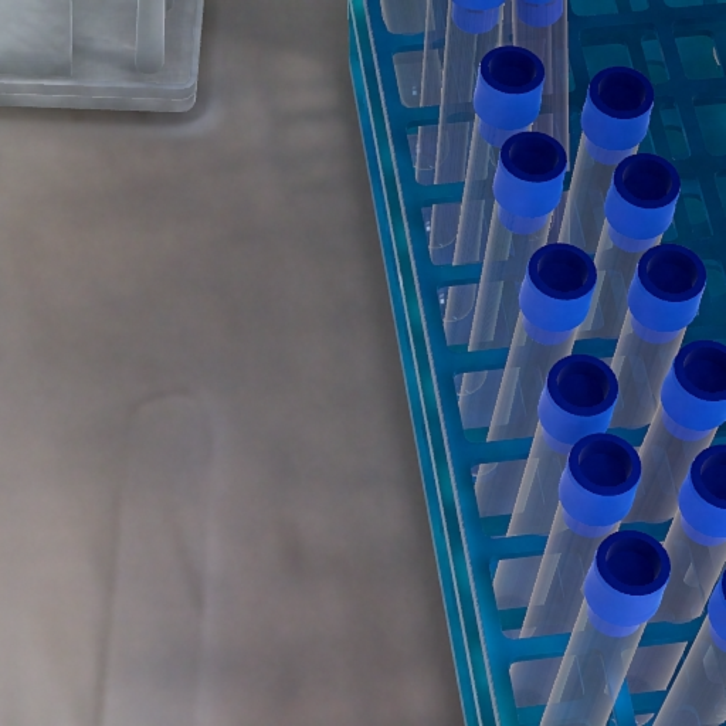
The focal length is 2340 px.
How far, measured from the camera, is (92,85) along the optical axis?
1.964ft

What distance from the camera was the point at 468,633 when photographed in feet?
1.586

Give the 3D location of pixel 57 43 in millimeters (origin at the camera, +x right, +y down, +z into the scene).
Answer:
(-78, -81, 595)

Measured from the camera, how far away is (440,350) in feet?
1.604

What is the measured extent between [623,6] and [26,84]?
15.3 cm

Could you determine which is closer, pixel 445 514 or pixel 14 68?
pixel 445 514

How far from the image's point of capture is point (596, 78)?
1.523 feet

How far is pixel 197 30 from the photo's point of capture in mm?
610

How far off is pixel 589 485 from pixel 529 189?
0.069 metres

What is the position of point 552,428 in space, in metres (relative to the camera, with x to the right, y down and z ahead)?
(0.034, 0.012, 0.427)

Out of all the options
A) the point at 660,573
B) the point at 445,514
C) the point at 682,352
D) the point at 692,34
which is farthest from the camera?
the point at 692,34

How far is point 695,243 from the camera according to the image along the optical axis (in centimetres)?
50.6

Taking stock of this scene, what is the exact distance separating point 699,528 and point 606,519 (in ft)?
0.055

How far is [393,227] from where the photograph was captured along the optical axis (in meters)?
0.544

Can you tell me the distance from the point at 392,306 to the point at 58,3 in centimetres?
11.3

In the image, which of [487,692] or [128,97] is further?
[128,97]

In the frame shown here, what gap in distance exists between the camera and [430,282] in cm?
49.9
